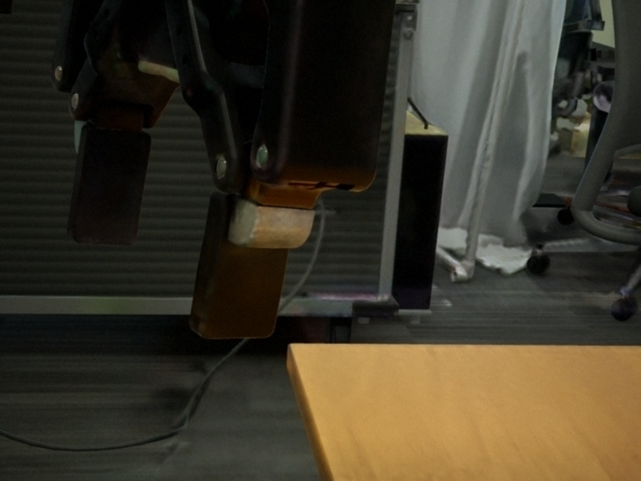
For this image, determine the depth of the surface at x=260, y=210. Use metres.
Answer: About 0.253 meters
Estimate the distance between the camera and the surface at x=577, y=366. Use metres.
Answer: About 0.689 meters
Is it the case that the surface at x=193, y=217 is closer to the camera than the surface at x=616, y=398? Write 1 for yes and 0 for no.
Answer: 0
The surface at x=179, y=2 and the surface at x=216, y=436: how much farther off is the second one, in metres?
Answer: About 1.843 meters
Depth estimate for the surface at x=71, y=428, please. Use metres.
Answer: About 2.106 meters
How far is the surface at x=260, y=210 located from the surface at x=193, y=217, in metres?
Answer: About 2.027 meters
